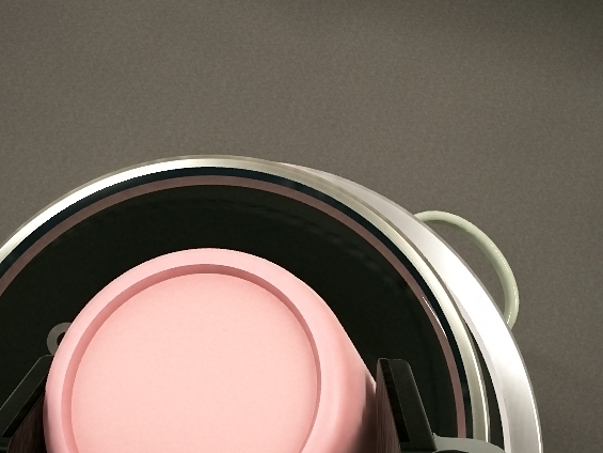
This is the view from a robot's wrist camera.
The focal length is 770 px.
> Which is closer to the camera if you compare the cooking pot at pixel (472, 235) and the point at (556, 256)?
cooking pot at pixel (472, 235)
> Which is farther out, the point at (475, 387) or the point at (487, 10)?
point at (487, 10)
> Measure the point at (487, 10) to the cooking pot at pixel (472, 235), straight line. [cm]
23.9
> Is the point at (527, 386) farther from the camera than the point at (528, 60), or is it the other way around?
point at (528, 60)
